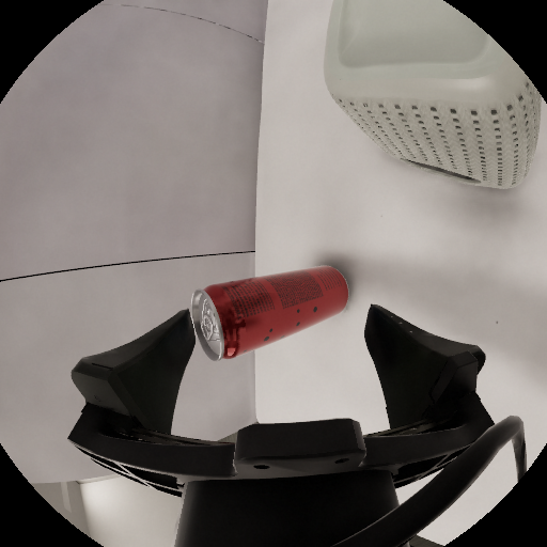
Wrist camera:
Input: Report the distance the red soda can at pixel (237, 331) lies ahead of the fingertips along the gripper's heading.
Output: 0.9 cm
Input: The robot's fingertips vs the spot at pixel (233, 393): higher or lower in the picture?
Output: higher
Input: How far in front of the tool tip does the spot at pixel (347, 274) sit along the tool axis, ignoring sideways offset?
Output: 10.3 cm
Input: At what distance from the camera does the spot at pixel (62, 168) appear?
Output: 14.5 cm
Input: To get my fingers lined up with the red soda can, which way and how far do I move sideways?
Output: 2.6 cm left
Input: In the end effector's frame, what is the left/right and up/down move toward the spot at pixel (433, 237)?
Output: 12.8 cm right, 4.3 cm up
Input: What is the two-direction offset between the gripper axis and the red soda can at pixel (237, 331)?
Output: 2.6 cm left, 1.3 cm down
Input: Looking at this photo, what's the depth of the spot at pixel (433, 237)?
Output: 14.8 cm
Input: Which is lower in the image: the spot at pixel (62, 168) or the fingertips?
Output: the fingertips
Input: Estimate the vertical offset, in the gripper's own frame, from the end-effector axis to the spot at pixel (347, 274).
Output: 1.2 cm down
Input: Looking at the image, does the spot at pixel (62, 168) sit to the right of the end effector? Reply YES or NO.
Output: NO
